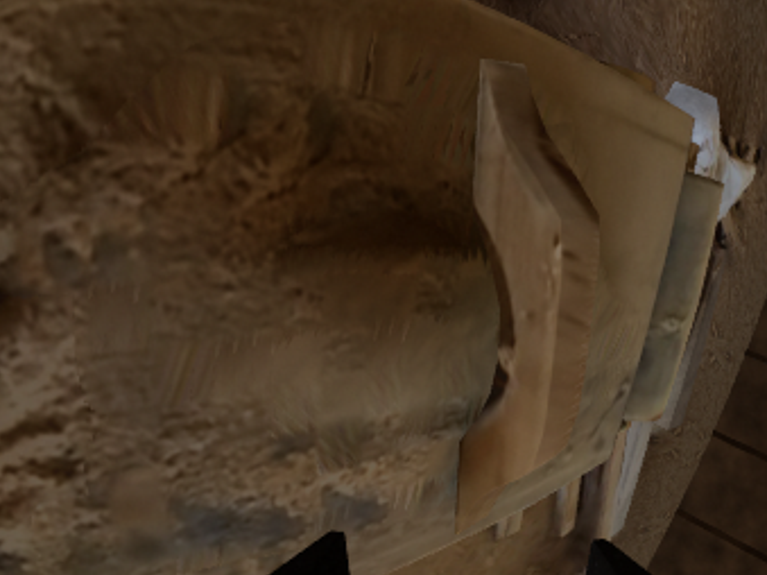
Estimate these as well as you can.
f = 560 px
Which would be closer to the fingertips, point (x=510, y=216) or point (x=544, y=444)?
Go with point (x=544, y=444).
Point (x=546, y=392): how far in front of the fingers, along the direction the hand points? Measure in m.
Still 0.072 meters.
Would the tool's pointing direction hit within 0.011 meters of point (x=546, y=392)?
No.
